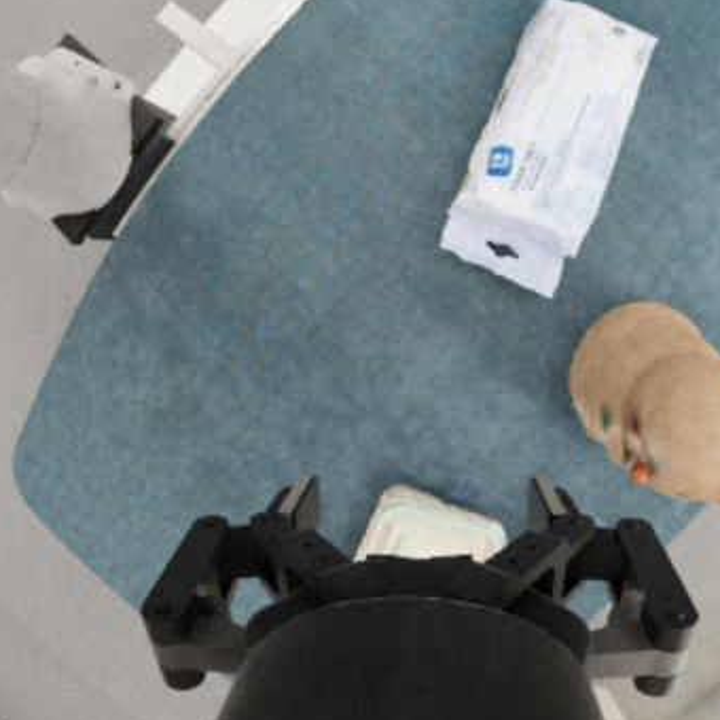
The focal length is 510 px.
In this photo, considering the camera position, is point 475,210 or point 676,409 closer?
point 676,409

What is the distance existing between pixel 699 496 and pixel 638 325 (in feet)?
0.521

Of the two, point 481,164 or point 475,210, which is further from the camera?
point 475,210

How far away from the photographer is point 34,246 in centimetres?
134.1

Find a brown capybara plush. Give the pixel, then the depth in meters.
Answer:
(653, 407), 0.273 meters

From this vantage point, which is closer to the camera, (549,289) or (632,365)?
(632,365)

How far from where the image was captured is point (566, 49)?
32.3 centimetres

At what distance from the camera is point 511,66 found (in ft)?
1.358

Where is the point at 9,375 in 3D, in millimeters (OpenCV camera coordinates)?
(-1183, 72, 1445)

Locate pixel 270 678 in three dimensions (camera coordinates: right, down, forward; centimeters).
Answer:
(-1.6, 4.9, 6.9)

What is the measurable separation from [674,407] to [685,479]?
4.7 centimetres

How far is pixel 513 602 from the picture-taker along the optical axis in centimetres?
11.3

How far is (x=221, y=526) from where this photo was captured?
15.7 cm

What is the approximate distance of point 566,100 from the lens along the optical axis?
328 millimetres

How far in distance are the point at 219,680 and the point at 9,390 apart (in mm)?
1232

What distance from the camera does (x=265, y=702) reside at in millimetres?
63

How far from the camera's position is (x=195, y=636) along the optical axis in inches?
4.43

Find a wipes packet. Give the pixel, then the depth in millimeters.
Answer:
(570, 68), 324 millimeters

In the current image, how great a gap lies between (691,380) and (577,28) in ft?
0.944
